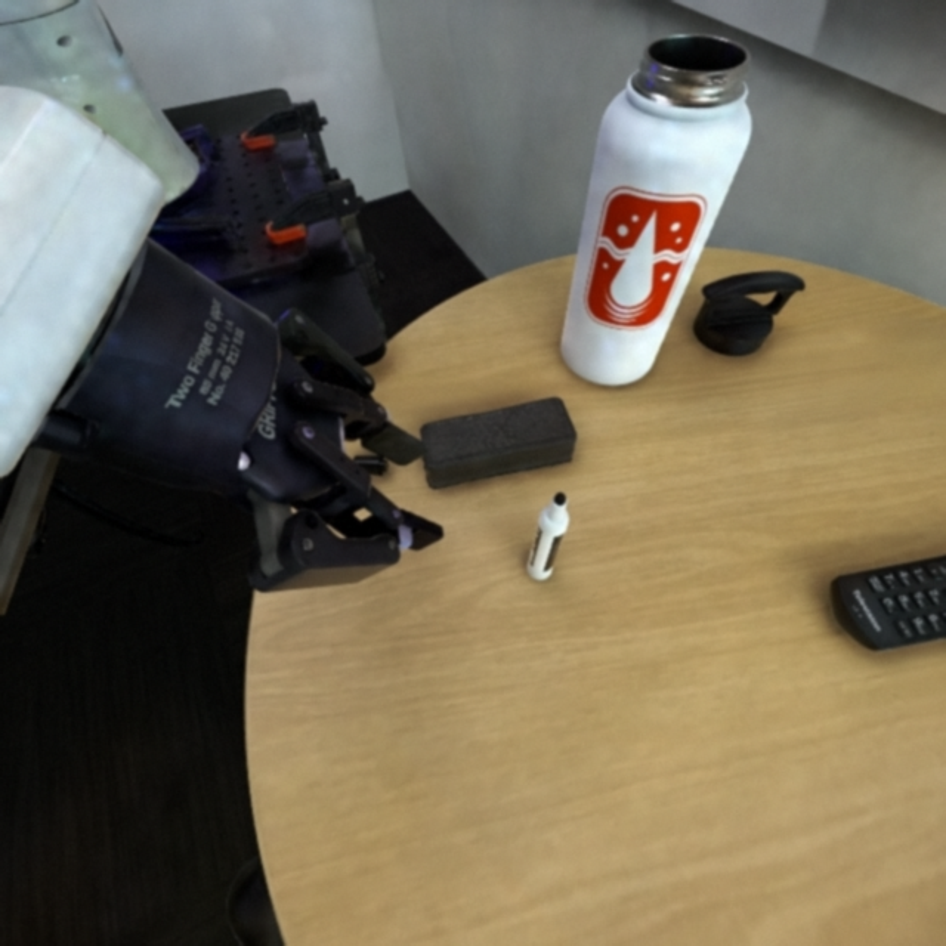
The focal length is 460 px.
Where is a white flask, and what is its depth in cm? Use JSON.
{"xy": [702, 120], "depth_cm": 25.7}
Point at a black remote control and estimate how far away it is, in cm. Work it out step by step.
Pixel: (881, 605)
Edges: (885, 566), (900, 647)
Span in pixels = √((900 - 885)² + (647 - 566)²) = 82 px
True span ≈ 5.3 cm
Depth = focal length × true span / span in pixels = 460 × 5.3 / 82 = 29.7 cm
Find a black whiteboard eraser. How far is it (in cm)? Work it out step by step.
Pixel: (476, 444)
Edges: (491, 411), (504, 474)
Span in pixels = √((504 - 491)² + (474 - 411)²) = 64 px
True span ≈ 5.4 cm
Depth = focal length × true span / span in pixels = 460 × 5.4 / 64 = 38.8 cm
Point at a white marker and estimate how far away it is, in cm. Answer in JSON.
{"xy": [541, 552], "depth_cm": 29.4}
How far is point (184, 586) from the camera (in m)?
1.031
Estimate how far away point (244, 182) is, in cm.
54.9
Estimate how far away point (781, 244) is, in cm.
62.7
